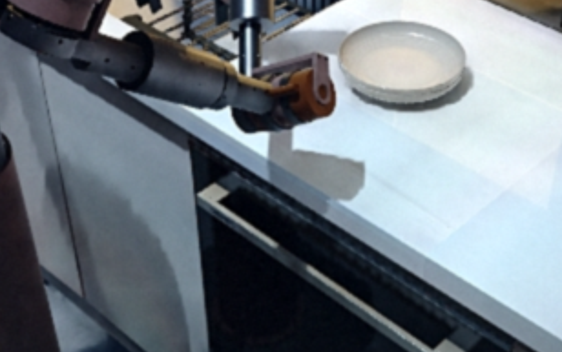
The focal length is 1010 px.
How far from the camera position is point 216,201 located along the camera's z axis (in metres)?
1.51

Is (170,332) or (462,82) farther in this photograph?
(170,332)

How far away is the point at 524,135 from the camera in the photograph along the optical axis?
1.42m

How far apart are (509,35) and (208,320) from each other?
0.72m

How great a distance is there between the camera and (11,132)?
2.04 meters

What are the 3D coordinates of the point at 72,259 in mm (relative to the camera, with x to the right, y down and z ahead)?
(-443, 178, 2145)

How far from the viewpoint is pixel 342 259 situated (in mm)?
1395

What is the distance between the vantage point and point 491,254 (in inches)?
48.88

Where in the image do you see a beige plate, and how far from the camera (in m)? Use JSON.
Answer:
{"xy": [369, 57], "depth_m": 1.555}

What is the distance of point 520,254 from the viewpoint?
1.24 metres

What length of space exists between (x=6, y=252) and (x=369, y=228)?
1.848 feet

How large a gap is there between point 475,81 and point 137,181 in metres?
0.61

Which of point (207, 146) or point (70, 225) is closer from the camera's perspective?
point (207, 146)

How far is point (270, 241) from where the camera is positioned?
144.6 cm

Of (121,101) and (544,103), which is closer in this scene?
(544,103)

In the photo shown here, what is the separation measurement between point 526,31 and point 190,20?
0.60m

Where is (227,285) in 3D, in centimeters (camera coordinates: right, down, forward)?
(-9.0, 18.2, 168.1)

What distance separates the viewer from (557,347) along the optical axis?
1.15 meters
